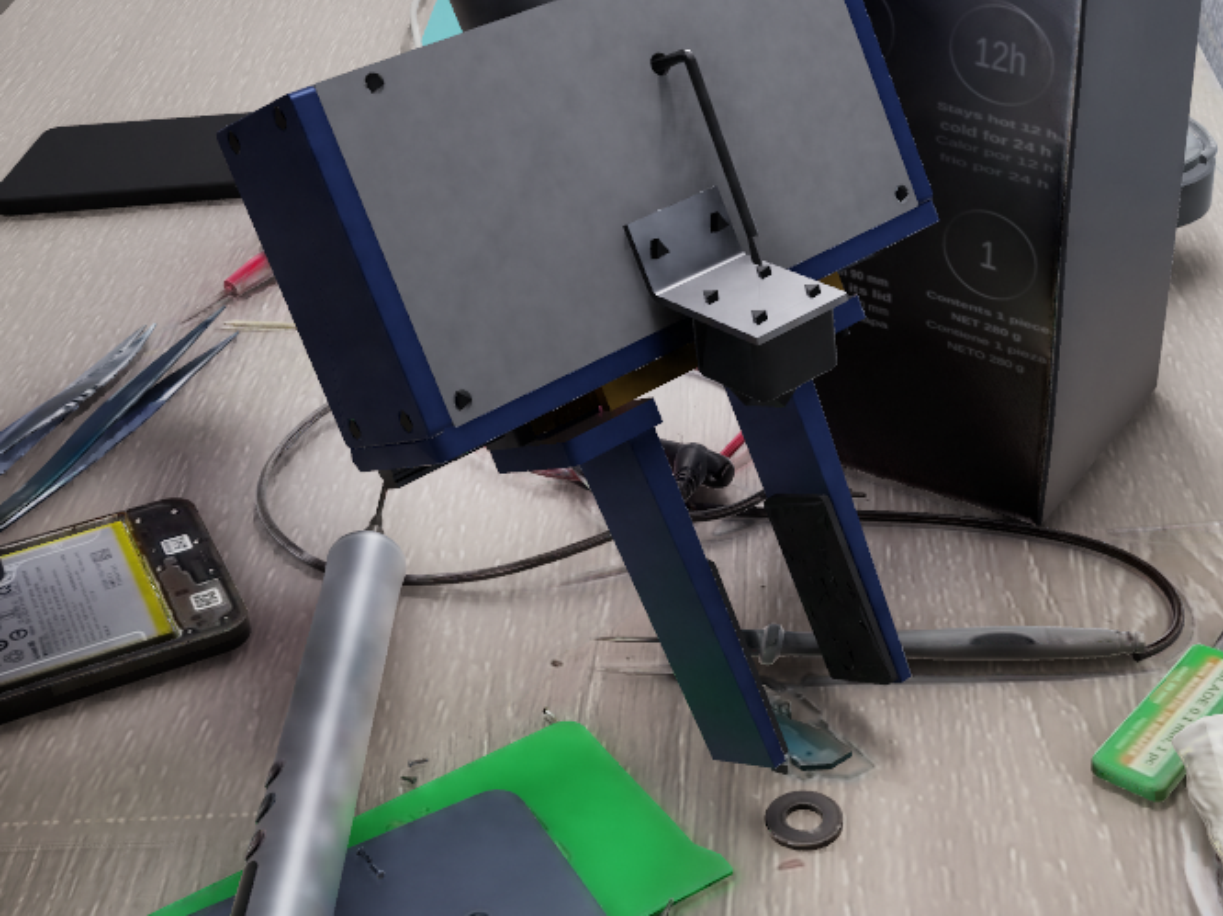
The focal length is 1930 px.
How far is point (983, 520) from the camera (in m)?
0.566
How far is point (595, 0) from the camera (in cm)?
43.4
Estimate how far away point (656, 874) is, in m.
0.454
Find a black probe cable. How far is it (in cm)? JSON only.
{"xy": [1161, 641], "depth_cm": 51.8}
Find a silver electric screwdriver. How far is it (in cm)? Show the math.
Position in the image: (314, 828)
Endpoints: (292, 695), (374, 716)
Span in the image = sqrt((374 - 292)^2 + (716 - 695)^2) = 85 px
Actual span ≈ 2.1 cm
Distance from the camera = focal length * actual span / span in the image = 1930 * 2.1 / 85 = 47.7 cm
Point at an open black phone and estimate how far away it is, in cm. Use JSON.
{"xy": [149, 588], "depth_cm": 54.5}
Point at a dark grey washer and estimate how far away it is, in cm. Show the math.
Position in the image: (818, 803)
Endpoints: (763, 821), (842, 821)
Span in the image = 842 - 763 = 79 px
Actual span ≈ 1.9 cm
Distance from the camera = focal length * actual span / span in the image = 1930 * 1.9 / 79 = 46.4 cm
